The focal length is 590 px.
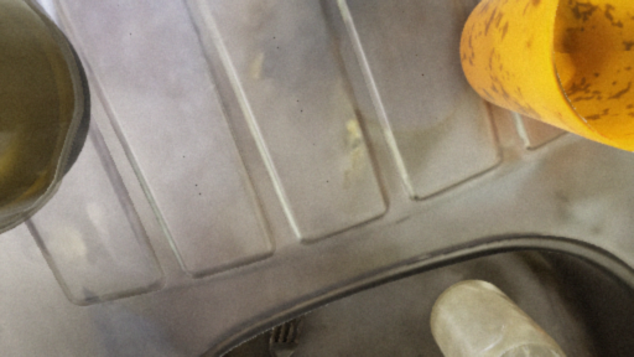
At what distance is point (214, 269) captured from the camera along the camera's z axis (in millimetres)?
330

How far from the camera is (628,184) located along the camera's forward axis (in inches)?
12.86

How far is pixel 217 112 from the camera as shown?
0.31 meters

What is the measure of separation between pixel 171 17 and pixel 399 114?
0.13 m

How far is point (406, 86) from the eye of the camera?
0.31 metres

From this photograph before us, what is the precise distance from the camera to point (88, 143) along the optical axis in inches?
12.42

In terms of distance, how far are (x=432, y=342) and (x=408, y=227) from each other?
8.08 inches

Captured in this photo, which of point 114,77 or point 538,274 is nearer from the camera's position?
point 114,77

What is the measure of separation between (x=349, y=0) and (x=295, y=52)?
0.04m

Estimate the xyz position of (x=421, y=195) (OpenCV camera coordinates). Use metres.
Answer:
(0.058, 0.009, 0.324)

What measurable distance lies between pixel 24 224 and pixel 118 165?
0.208 feet

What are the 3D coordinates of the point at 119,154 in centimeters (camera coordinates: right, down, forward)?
(-10.7, -1.3, 31.9)

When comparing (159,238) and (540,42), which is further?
(159,238)

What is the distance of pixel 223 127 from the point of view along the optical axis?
0.32m

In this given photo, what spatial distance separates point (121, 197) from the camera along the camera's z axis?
0.32m

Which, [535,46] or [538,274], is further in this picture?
[538,274]

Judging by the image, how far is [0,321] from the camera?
13.22 inches
